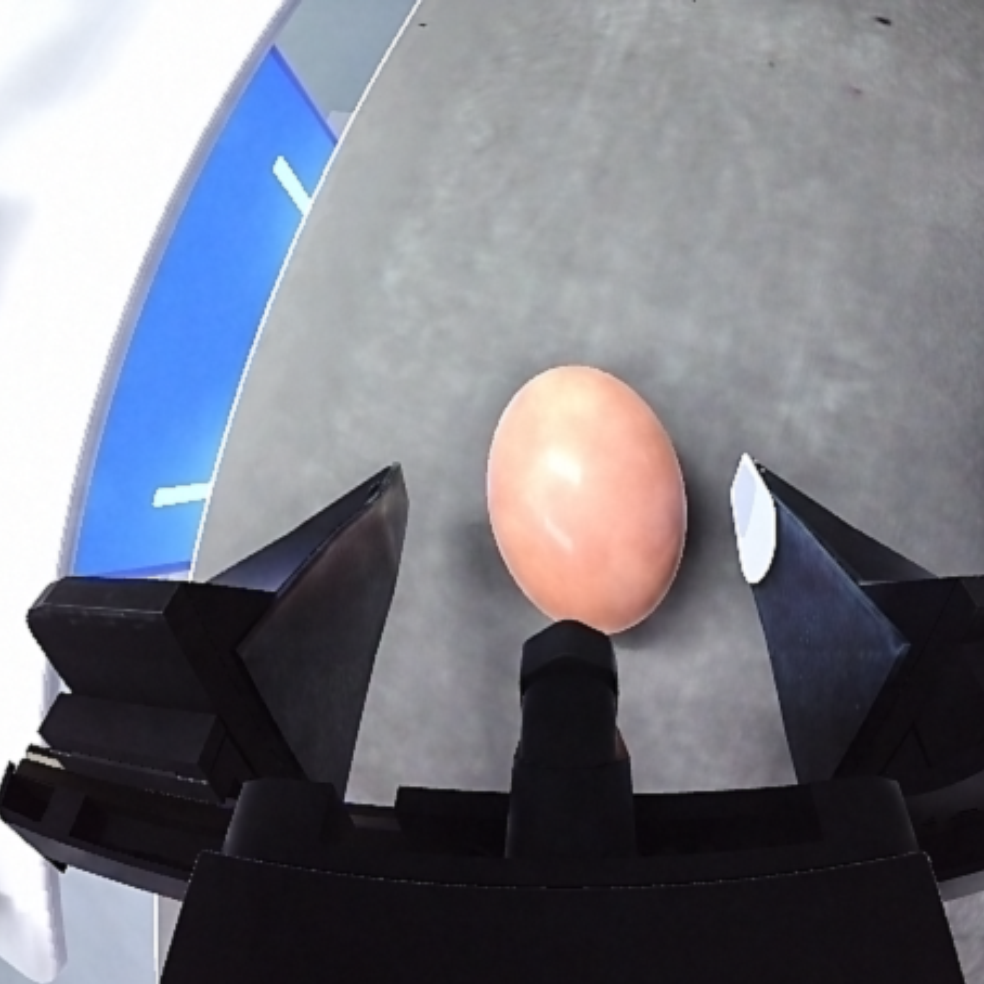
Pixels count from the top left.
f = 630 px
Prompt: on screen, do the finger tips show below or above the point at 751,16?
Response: Below.

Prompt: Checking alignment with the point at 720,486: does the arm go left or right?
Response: Right.

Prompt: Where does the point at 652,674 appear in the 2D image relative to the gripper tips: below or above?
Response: Below.

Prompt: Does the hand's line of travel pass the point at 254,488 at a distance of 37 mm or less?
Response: No.

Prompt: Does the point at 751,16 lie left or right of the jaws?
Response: Right.

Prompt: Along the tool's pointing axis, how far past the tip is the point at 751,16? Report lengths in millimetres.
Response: 103 mm.

